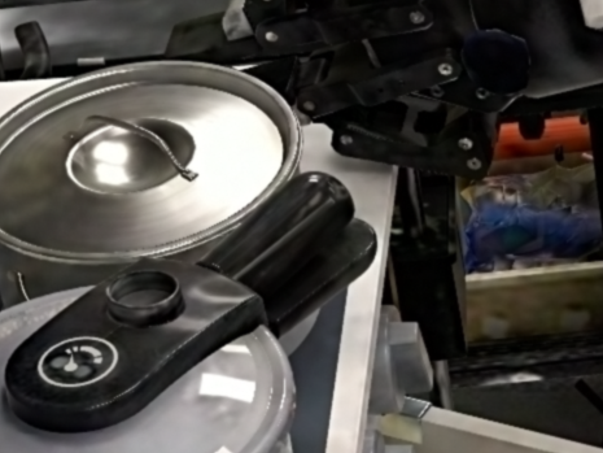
Can you tell how far the silver cookware @ 106,144 is from the camera? Answer in a sentence.
Answer: The silver cookware @ 106,144 sits about 5.3 ft away.
I'm checking: the grey cookware @ 186,384 further than 10 ft from the camera? Write 1 for yes and 0 for no.
Answer: 0
Find the depth of the surface at 249,177. Tell me briefly.
Answer: 5.2 ft.
Compare the surface at 184,306 with the surface at 534,231: which one is closer to the camera? Tell me briefly.
Answer: The surface at 184,306, I think.
The silver cookware @ 106,144 from the surface at 69,107, distance? Tell me briefly.
Answer: Close to 0.1 ft.
